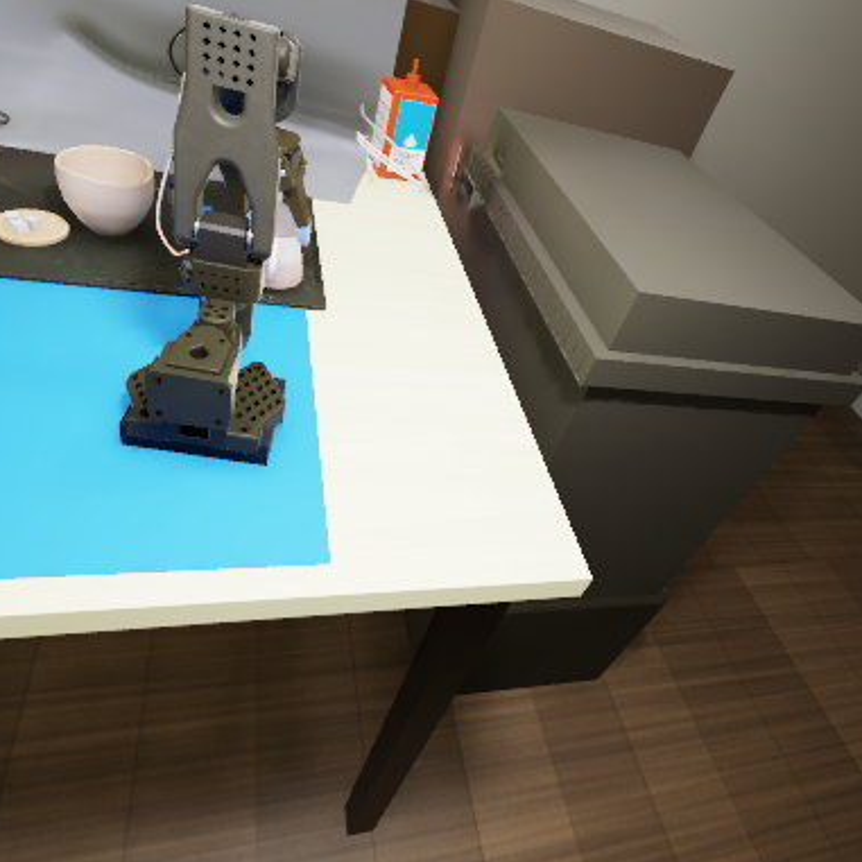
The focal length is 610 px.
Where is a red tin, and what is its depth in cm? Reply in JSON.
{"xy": [415, 98], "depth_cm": 85.1}
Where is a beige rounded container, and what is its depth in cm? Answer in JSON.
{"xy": [107, 177], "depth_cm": 61.8}
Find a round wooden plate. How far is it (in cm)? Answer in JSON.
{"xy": [41, 236], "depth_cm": 57.3}
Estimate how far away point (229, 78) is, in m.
0.36
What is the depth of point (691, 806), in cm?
109.9
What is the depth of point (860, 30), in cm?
143.8
